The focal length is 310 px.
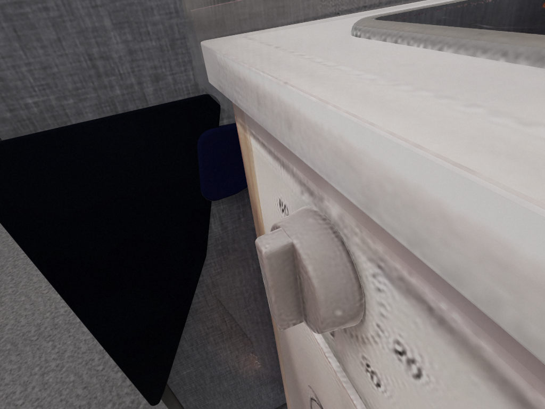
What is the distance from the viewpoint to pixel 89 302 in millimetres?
287

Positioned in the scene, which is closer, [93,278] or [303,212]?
[303,212]

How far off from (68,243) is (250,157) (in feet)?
0.606

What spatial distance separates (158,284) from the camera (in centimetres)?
30.8

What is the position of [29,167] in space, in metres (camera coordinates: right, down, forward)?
(-0.166, -0.025, 0.211)

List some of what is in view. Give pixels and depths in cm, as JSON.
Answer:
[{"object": "oven knob", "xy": [294, 263], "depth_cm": 9.5}]

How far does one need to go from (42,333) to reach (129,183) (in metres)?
0.790

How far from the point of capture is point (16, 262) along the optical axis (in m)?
1.010

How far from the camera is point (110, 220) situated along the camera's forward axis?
0.832 feet

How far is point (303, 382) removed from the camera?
0.688 ft

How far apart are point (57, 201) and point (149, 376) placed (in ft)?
0.850

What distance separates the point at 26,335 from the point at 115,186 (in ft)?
2.675

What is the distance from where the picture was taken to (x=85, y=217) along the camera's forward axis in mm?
244

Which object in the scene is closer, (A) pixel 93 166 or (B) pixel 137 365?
(A) pixel 93 166

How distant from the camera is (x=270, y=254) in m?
0.090

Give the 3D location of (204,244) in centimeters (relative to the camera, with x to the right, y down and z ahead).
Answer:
(-6.7, 4.0, 30.6)

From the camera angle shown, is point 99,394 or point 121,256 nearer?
point 121,256

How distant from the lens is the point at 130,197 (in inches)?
9.86
